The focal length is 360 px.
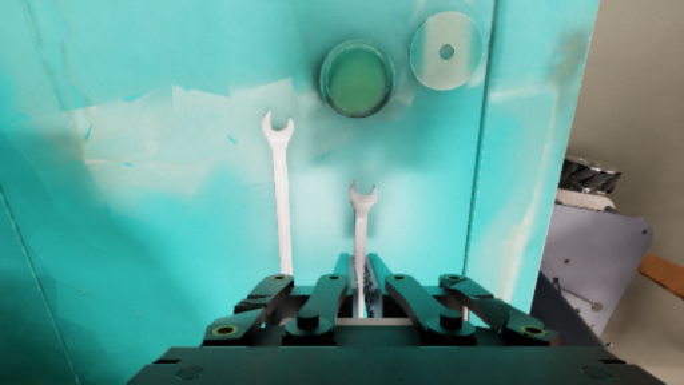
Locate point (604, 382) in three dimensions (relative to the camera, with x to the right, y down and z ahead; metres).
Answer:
(0.045, 0.032, 0.062)

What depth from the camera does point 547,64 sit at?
0.611 feet

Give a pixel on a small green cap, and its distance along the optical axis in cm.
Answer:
(354, 68), 17.7 cm

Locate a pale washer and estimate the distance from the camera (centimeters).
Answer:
(454,72), 19.1 centimeters

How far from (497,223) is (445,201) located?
35 mm

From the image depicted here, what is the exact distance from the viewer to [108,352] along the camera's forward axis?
0.269m

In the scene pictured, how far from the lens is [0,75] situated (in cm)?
19.5

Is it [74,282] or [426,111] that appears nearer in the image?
[426,111]

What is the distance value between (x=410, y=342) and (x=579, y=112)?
3.920 feet

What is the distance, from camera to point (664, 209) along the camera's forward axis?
1.160 m

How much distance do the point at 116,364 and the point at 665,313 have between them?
68.10 inches

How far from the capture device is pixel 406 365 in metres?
0.067

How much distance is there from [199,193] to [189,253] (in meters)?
0.044

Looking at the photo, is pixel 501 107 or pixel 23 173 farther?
pixel 23 173

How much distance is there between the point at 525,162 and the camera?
0.207 metres

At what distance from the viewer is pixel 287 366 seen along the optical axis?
0.067 m

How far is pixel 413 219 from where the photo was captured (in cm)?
22.6

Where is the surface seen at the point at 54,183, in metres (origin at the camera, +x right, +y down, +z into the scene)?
(-0.173, -0.005, 0.218)

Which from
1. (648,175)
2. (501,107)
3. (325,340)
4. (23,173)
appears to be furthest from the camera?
(648,175)
